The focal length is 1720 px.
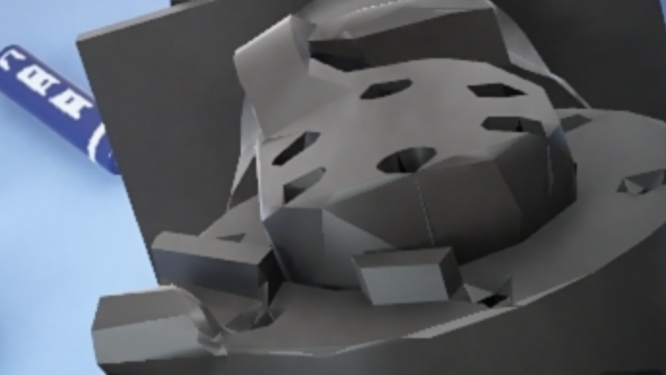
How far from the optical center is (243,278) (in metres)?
0.184

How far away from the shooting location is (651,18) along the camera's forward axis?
31.0 centimetres

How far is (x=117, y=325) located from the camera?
0.584 feet

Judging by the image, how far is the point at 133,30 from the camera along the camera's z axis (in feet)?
1.003

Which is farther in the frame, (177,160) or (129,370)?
(177,160)

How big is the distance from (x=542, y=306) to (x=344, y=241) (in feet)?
0.076

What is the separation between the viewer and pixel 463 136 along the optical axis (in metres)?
0.179

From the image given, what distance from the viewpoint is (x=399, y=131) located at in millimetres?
185

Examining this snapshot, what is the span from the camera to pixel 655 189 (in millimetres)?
180

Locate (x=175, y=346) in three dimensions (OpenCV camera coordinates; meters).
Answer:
(-0.016, 0.016, 0.176)

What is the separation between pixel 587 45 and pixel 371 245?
14.4 cm

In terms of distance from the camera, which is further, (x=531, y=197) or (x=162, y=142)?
(x=162, y=142)

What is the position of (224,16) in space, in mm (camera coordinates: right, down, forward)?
(-19, -30, 306)

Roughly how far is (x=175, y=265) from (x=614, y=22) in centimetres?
14.0

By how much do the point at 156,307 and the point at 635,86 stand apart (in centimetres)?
15.8

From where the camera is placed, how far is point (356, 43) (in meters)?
0.234

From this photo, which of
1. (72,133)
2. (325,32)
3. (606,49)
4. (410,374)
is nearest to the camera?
(410,374)

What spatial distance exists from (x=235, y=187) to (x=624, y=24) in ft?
0.314

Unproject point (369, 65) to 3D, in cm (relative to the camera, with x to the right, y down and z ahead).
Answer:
(0.5, -1.7, 23.6)

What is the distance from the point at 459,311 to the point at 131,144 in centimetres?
15.6

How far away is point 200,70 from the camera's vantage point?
1.013 feet

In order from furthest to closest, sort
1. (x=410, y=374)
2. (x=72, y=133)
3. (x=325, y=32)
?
1. (x=72, y=133)
2. (x=325, y=32)
3. (x=410, y=374)

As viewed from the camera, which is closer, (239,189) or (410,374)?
(410,374)
